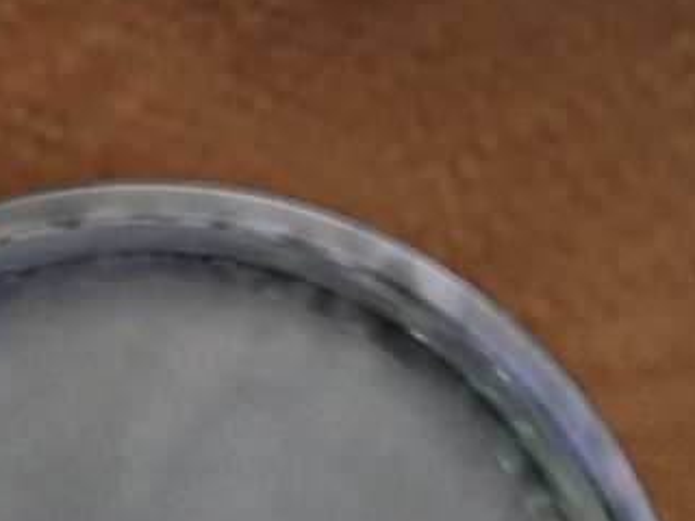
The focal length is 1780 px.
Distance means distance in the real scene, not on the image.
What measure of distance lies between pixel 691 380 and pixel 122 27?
0.061 m

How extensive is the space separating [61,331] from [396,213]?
0.057 m

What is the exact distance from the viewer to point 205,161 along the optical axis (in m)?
0.161

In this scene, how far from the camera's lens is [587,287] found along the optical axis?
0.537 feet

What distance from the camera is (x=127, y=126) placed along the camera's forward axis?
0.528ft

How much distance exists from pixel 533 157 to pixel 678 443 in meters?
0.029

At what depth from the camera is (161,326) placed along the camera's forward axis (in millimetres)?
112

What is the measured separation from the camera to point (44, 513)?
0.365 ft

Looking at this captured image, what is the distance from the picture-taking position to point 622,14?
16.4 cm

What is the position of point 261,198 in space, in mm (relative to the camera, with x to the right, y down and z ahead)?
(-5, -4, 105)

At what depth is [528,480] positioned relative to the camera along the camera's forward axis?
11.3cm

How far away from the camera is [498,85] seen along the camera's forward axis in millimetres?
163

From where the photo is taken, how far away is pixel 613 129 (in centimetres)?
16.4

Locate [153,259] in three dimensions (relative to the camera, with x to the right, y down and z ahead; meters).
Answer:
(-0.012, 0.000, 0.112)

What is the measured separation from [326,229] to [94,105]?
0.200ft

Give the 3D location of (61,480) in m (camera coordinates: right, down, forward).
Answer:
(-0.018, 0.014, 0.111)

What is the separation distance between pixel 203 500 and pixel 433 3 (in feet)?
0.217
